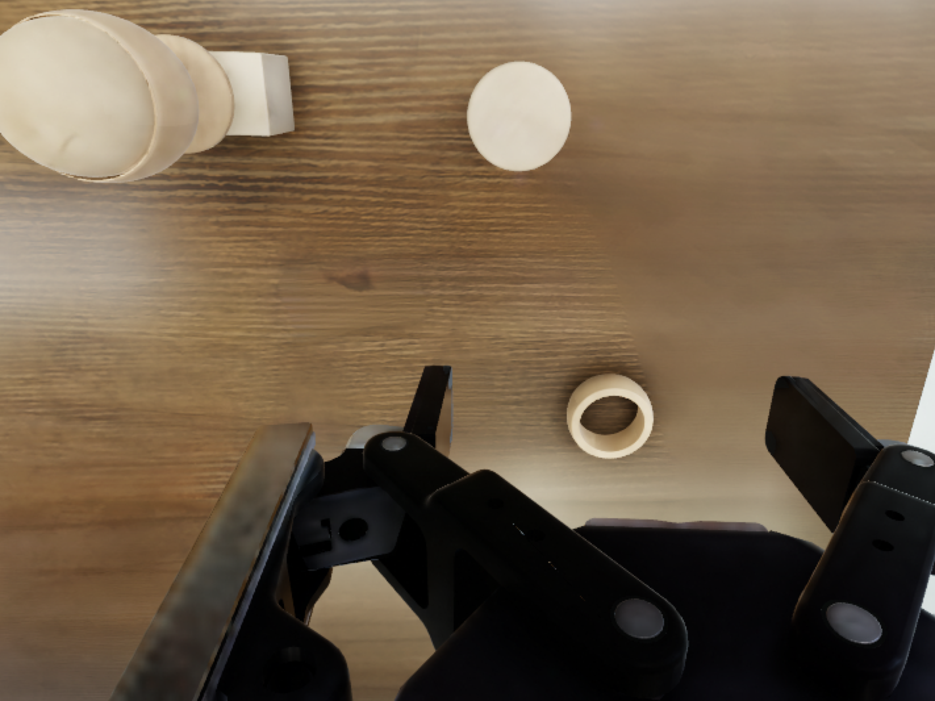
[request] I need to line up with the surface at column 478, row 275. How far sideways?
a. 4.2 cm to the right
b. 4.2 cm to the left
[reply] b
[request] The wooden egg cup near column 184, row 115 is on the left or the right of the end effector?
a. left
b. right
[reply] a
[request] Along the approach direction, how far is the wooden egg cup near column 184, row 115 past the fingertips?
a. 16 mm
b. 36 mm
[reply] b
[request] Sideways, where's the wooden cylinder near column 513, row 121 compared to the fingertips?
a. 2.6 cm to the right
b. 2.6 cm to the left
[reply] b
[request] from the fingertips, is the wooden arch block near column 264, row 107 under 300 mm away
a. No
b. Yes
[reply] b
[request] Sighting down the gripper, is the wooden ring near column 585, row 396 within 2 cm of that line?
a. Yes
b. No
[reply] b
